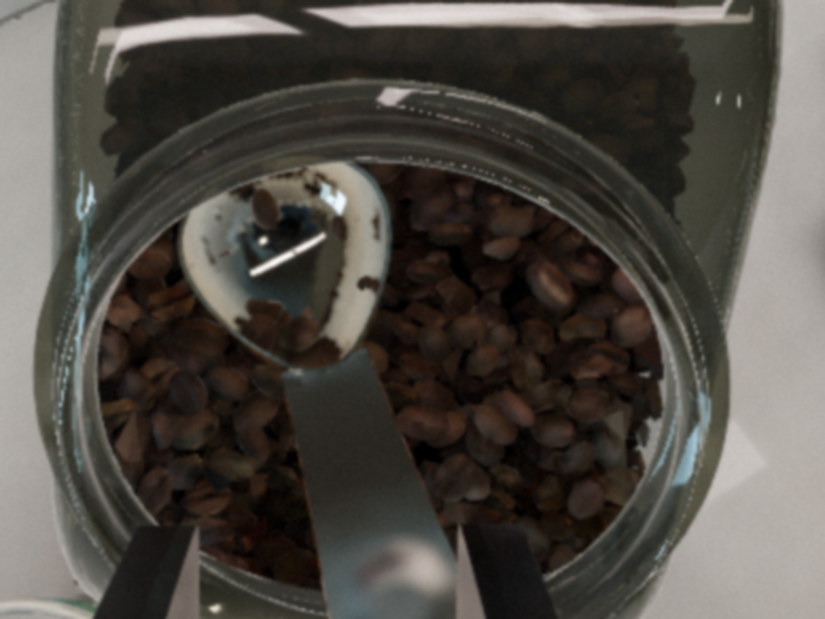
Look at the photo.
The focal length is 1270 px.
> Say whether the spot at pixel (344, 590) is less than 150 millimetres from the pincer tips. Write 1 for yes and 0 for no.
1
